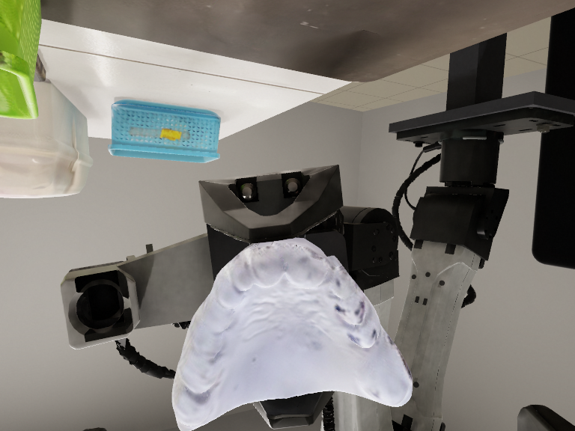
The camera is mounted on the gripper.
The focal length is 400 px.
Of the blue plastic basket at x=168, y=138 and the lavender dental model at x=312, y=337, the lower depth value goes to the lavender dental model.
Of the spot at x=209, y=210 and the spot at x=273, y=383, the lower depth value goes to the spot at x=273, y=383.
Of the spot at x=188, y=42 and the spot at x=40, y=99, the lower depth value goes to the spot at x=188, y=42.
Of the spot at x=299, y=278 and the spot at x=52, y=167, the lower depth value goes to the spot at x=299, y=278.
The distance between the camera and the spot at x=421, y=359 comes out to 41.7 cm.
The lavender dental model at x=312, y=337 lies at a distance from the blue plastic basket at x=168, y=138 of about 43.6 cm.
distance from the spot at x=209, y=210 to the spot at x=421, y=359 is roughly 33.1 cm
